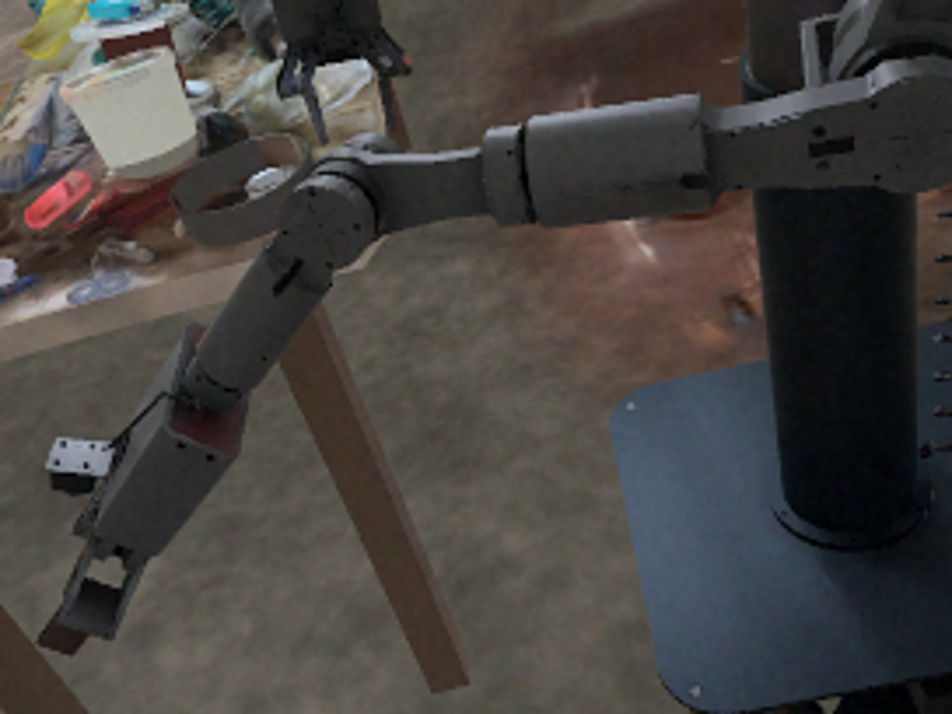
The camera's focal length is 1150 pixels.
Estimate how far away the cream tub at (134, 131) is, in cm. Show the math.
Physical size ≈ 9.8 cm
Edges: (94, 143), (188, 107)
Size in the image = √((188 - 94)² + (143 - 107)²) = 101 px
Distance from the camera = focal length × physical size / size in the image = 1150 × 9.8 / 101 = 111.6 cm
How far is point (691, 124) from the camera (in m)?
0.543
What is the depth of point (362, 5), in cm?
104.5
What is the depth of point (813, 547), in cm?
132.1
